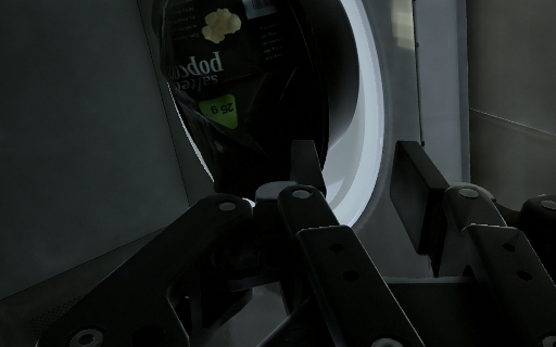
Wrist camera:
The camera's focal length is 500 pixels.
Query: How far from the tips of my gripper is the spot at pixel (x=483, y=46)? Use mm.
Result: approx. 159 millimetres
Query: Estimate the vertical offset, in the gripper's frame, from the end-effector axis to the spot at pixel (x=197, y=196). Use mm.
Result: 189 millimetres down
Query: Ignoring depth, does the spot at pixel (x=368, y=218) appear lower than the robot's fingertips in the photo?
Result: yes
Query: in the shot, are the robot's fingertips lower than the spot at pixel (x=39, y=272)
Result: no
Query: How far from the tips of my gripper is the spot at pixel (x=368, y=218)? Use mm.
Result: approx. 169 millimetres
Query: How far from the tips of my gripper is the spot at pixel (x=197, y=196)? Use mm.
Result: approx. 403 millimetres
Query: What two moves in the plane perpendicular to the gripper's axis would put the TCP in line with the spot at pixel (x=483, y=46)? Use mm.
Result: 94 millimetres to the right, 16 millimetres up
